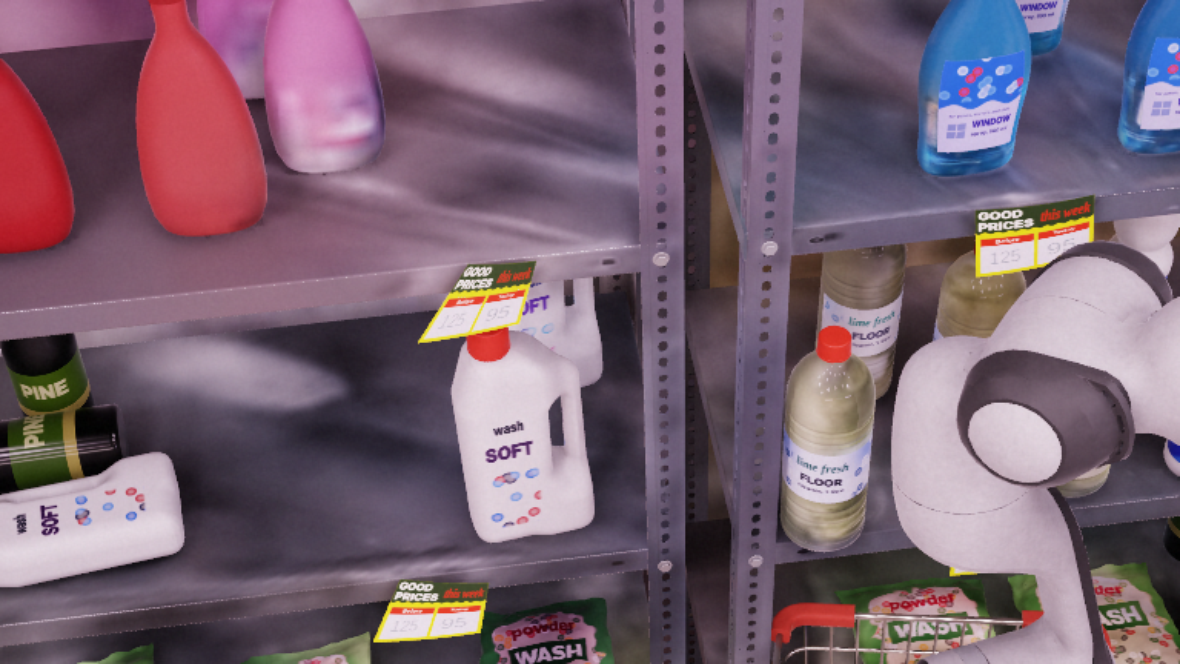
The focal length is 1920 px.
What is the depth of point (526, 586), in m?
2.30
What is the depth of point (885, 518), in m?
1.85
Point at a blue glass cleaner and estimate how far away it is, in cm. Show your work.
Location: (977, 128)
Endpoints: (917, 88), (1026, 88)
Size in the image = 1026 - 917 = 109 px
True size ≈ 8.9 cm
Distance = focal length * true size / size in the image = 1920 * 8.9 / 109 = 156.8 cm
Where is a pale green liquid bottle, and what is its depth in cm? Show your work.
Location: (833, 507)
Endpoints: (783, 448), (871, 454)
Size in the image = sqrt((871 - 783)^2 + (454 - 448)^2) = 88 px
True size ≈ 7.9 cm
Distance = focal length * true size / size in the image = 1920 * 7.9 / 88 = 172.4 cm
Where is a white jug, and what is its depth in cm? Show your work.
Location: (509, 501)
Endpoints: (459, 442), (583, 425)
Size in the image = sqrt((583 - 459)^2 + (442 - 425)^2) = 125 px
True size ≈ 11.8 cm
Distance = focal length * true size / size in the image = 1920 * 11.8 / 125 = 181.2 cm
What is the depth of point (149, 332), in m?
2.12
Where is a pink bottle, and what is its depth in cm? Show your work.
Location: (311, 119)
Endpoints: (264, 88), (380, 83)
Size in the image = sqrt((380 - 264)^2 + (88 - 83)^2) = 116 px
True size ≈ 9.6 cm
Distance = focal length * true size / size in the image = 1920 * 9.6 / 116 = 158.9 cm
